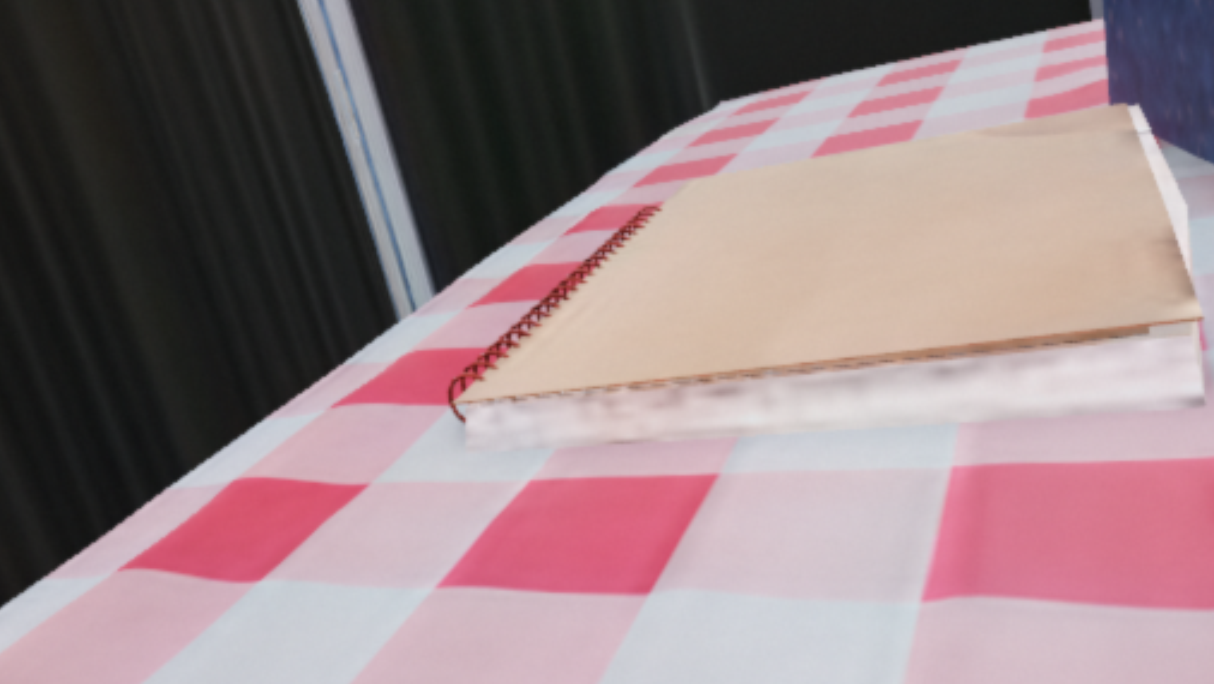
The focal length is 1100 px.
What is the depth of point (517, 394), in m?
0.24
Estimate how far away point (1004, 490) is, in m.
0.17
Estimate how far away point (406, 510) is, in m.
0.23
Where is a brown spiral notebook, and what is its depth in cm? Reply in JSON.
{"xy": [850, 320], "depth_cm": 22.6}
